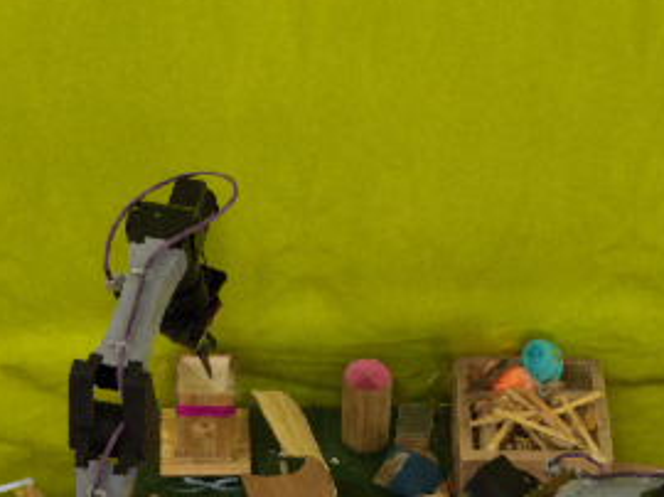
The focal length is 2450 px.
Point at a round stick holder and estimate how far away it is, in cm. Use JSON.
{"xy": [360, 421], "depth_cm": 317.6}
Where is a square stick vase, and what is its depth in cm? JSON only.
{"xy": [205, 429], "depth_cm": 315.7}
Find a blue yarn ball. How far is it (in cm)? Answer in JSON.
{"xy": [537, 350], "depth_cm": 315.5}
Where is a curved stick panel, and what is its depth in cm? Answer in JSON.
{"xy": [318, 483], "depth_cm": 311.2}
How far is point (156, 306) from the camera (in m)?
2.806
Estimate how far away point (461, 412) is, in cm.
313.9
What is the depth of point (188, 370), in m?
3.204
